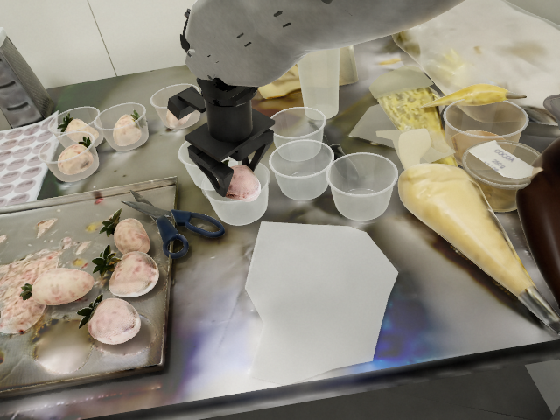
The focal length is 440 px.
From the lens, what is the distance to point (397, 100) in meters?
0.80

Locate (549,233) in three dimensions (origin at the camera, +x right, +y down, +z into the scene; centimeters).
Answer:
(31.1, 2.7, 50.8)

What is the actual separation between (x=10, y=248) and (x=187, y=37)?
469 millimetres

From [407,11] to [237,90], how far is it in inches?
12.44

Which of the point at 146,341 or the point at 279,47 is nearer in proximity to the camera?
the point at 279,47

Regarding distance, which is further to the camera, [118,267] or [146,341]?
[118,267]

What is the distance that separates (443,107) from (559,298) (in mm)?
436

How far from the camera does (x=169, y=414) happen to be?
0.47 meters

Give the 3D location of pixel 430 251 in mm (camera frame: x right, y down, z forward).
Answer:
(195, 54, 569)

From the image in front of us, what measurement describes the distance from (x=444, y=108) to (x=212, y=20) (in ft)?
1.93

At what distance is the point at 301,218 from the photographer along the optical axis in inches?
25.45

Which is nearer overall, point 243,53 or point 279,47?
point 279,47

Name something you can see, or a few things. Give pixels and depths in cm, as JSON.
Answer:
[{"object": "empty clear cup", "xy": [292, 173], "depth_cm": 72.3}, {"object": "flat sheet", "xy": [340, 318], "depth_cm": 50.4}]

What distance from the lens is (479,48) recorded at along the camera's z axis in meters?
0.76

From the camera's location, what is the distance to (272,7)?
283mm

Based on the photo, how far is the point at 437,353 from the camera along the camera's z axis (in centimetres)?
46.5

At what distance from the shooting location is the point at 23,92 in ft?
3.02

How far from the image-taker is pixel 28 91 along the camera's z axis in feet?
3.05
